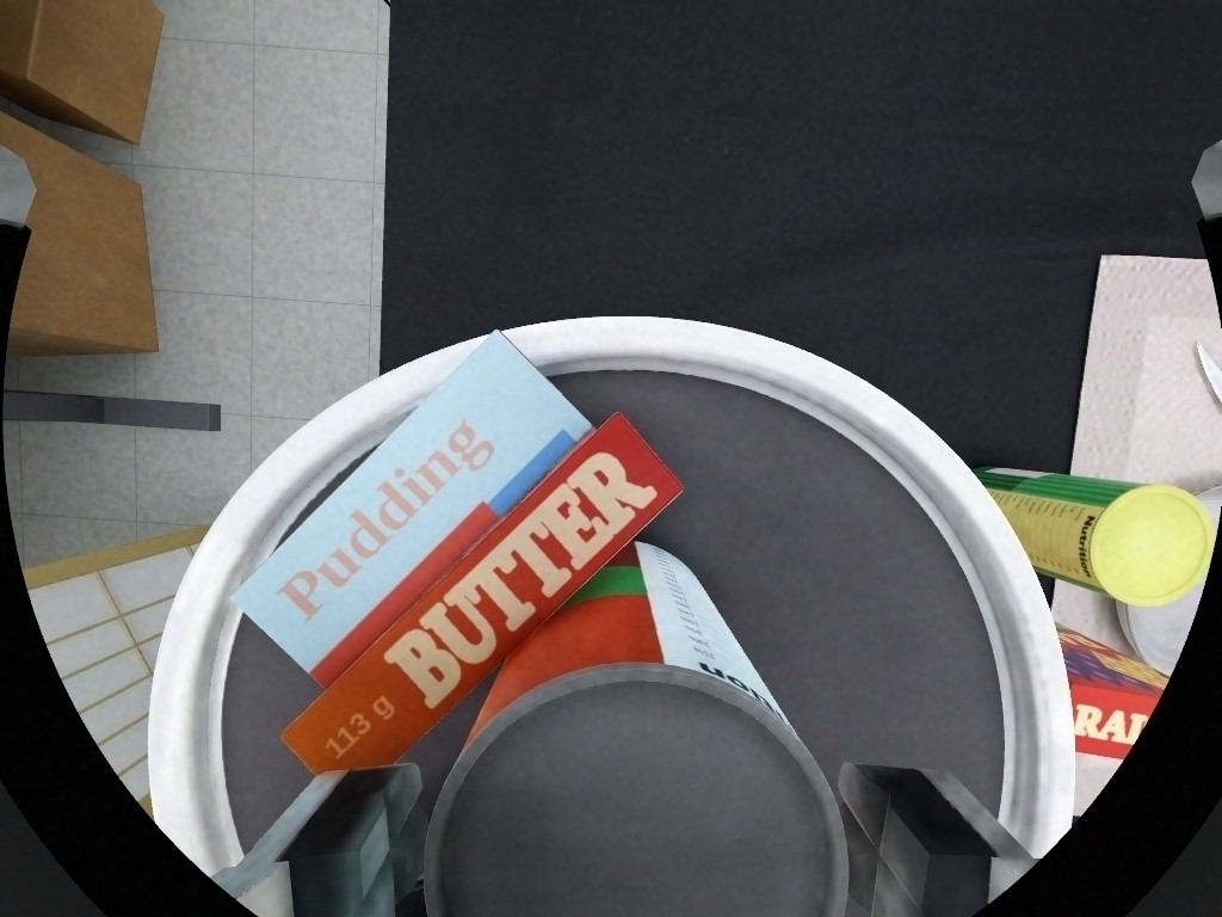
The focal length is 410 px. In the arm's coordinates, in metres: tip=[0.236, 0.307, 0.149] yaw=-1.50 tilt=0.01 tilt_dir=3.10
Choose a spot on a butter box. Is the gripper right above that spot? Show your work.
Butter box: pixel (493, 615)
Going straight down, the gripper lands at: (623, 636)
Gap right in the picture ≈ -0.029 m
Gap up in the picture ≈ 0.029 m
Picture right, in the arm's axes = (cos(yaw), sin(yaw)) = (cos(-1.50), sin(-1.50)) = (0.071, -0.997)
Picture up, in the arm's axes = (-sin(yaw), cos(yaw)) = (0.997, 0.071)
Move = gap right × picture right + gap up × picture up = -0.029 × (0.071, -0.997) + 0.029 × (0.997, 0.071) = (0.027, 0.031) m
Target = tip + move = (0.236, 0.307) + (0.027, 0.031) = (0.263, 0.338) m
Distance to move = √(0.027² + 0.031²) = 0.041 m
Lined up (within 0.02 m)? 0.041 ≥ 0.02, so no
